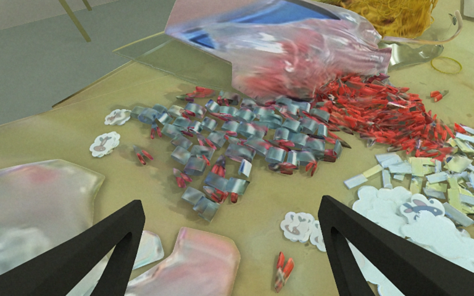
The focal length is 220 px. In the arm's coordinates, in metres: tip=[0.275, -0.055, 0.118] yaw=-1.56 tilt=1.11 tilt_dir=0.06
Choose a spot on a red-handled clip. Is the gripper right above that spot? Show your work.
Red-handled clip: pixel (281, 281)
Spot straight below the gripper: (247, 255)
Offset right in the picture: about 0.035 m
Offset up in the picture: about -0.026 m
Picture right, in the arm's axes = (cos(yaw), sin(yaw)) = (cos(-1.56), sin(-1.56)) = (0.011, -1.000)
Picture up, in the arm's axes = (-sin(yaw), cos(yaw)) = (1.000, 0.011)
Move = offset right * picture right + offset up * picture up = 0.035 * (0.011, -1.000) + (-0.026) * (1.000, 0.011) = (-0.026, -0.035) m
New position = tip + move = (0.275, -0.055) + (-0.026, -0.035) = (0.249, -0.090) m
Distance to move = sqrt((-0.026)^2 + (-0.035)^2) = 0.044 m
Lined up (within 0.02 m)? 0.044 >= 0.02, so no
